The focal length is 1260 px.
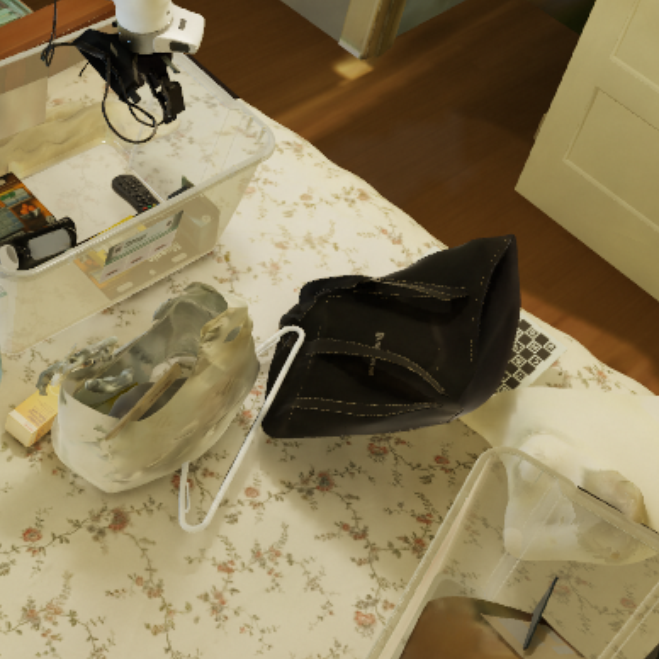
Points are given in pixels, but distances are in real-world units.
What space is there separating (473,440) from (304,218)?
1.724ft

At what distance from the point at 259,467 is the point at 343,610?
0.262 meters

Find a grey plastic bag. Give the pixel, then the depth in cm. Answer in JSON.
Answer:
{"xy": [185, 423], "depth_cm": 176.8}

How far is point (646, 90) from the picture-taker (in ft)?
10.706

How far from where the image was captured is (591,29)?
10.818 feet

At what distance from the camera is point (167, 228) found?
1961 mm

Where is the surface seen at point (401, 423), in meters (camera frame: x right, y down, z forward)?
(0.102, 0.134, 1.805)

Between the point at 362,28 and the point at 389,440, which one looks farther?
the point at 362,28

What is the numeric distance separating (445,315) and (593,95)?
63.16 inches

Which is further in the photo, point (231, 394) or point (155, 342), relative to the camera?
point (155, 342)

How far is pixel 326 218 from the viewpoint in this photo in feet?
7.543

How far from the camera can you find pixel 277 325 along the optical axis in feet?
6.955

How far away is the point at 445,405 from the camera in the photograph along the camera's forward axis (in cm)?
187.7

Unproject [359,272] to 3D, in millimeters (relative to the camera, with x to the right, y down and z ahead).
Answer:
(53, -101, 2235)

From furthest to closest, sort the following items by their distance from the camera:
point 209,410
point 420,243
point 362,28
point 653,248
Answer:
point 362,28
point 653,248
point 420,243
point 209,410

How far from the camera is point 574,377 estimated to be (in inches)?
86.56

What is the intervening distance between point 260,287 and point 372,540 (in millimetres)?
513

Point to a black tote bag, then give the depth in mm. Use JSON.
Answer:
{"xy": [343, 369], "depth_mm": 1959}

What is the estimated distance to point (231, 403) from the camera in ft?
6.034
